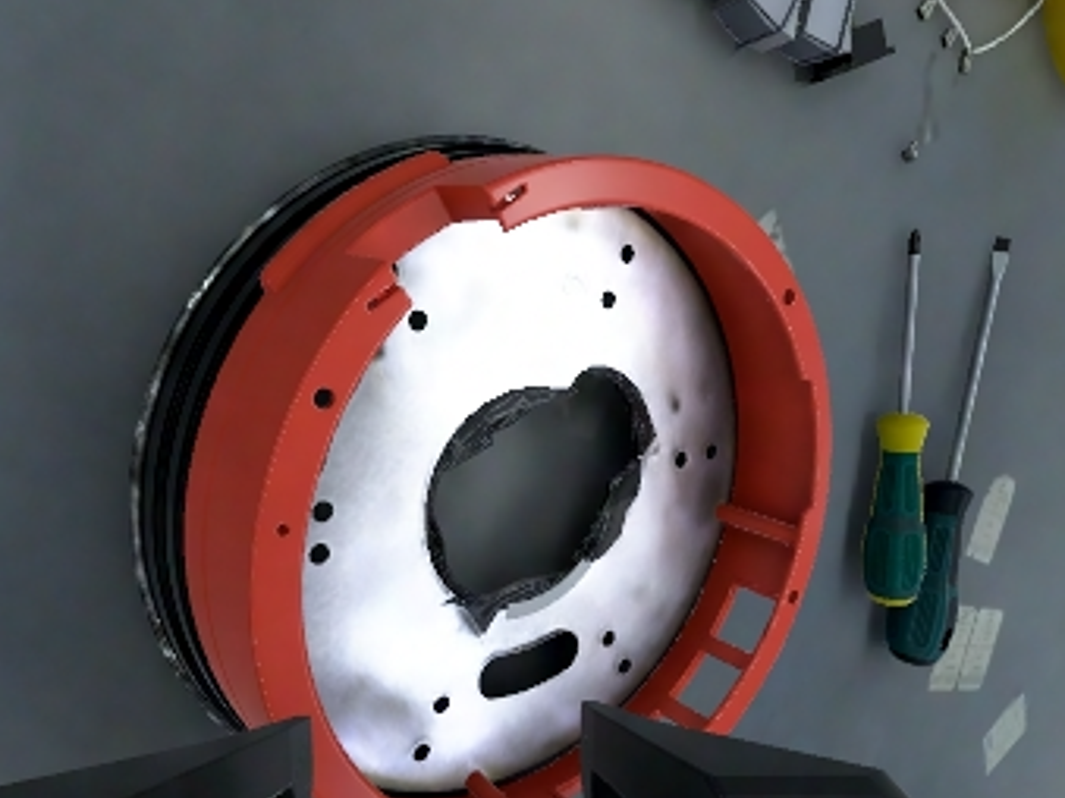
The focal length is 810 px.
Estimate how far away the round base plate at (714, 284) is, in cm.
27.9
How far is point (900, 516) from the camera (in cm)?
42.9
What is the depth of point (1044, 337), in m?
0.53
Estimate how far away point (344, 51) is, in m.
0.24
